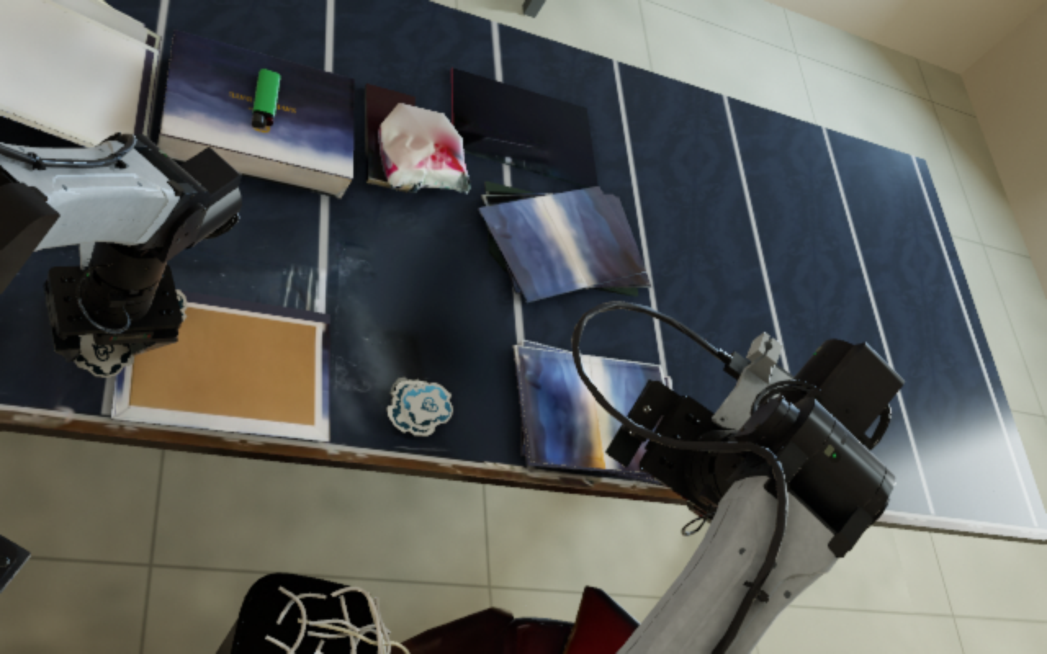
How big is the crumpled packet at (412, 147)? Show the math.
Actual size ≈ 10.8 cm
Edges: (379, 147), (462, 149)
Size in the image = sqrt((462 - 379)^2 + (149 - 147)^2) = 83 px
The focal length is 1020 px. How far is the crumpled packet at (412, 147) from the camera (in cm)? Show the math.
Distance = focal length * actual size / size in the image = 1020 * 10.8 / 83 = 132.7 cm
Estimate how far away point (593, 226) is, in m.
1.376
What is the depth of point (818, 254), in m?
1.595
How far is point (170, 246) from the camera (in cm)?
77.5
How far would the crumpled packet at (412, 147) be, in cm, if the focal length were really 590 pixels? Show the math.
Distance = focal length * actual size / size in the image = 590 * 10.8 / 83 = 76.8 cm
